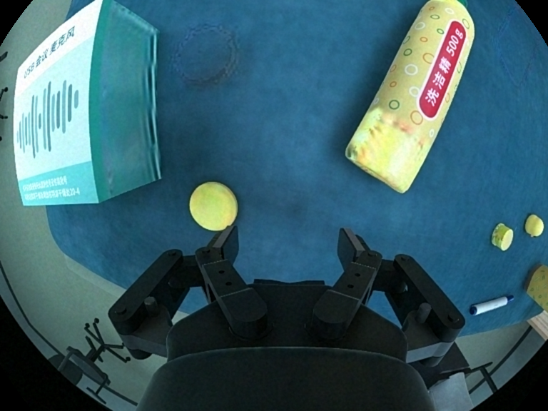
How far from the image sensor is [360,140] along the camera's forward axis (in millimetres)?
142

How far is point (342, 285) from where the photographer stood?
0.076m

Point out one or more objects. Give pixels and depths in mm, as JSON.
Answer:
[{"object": "yellow squeeze bottle", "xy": [424, 102], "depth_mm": 114}, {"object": "white marker pen", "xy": [501, 300], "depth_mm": 216}]

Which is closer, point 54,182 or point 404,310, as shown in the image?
point 404,310

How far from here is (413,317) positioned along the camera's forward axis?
0.068 m

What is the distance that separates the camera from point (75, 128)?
4.02 inches

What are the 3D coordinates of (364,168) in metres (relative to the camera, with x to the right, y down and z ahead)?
(0.080, -0.033, 0.181)

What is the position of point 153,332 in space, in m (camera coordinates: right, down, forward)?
(-0.045, 0.047, 0.063)

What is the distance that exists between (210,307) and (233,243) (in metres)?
0.072

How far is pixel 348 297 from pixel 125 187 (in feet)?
0.564

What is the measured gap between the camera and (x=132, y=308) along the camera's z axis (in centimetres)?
6.4

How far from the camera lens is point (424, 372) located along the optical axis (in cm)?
35.1

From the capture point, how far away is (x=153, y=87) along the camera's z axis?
0.563 feet

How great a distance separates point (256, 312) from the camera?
0.198 ft

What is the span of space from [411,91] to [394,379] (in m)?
0.160

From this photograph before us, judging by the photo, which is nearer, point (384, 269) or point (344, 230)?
point (384, 269)

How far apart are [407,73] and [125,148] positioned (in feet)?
0.731

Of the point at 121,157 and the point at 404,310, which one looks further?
the point at 121,157
